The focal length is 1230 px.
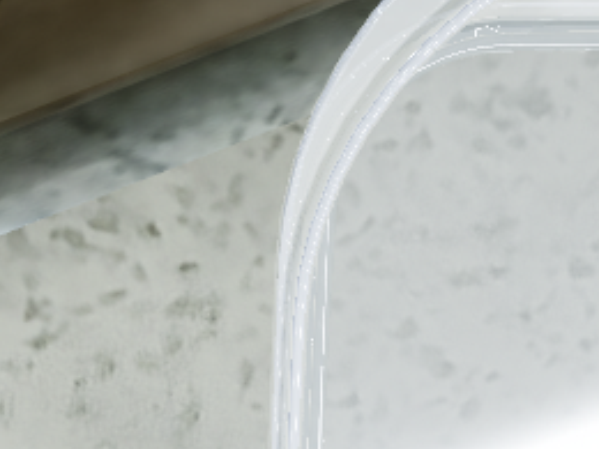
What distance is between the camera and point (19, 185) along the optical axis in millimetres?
185

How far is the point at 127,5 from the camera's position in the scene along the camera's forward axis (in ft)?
1.75

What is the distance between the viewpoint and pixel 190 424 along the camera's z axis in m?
0.20

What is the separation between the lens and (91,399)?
7.62 inches

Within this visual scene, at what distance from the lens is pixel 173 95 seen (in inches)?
7.39

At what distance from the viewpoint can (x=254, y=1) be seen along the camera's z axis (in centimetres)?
41.5

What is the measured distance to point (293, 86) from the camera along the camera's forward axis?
0.615ft

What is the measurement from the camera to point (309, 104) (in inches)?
7.37
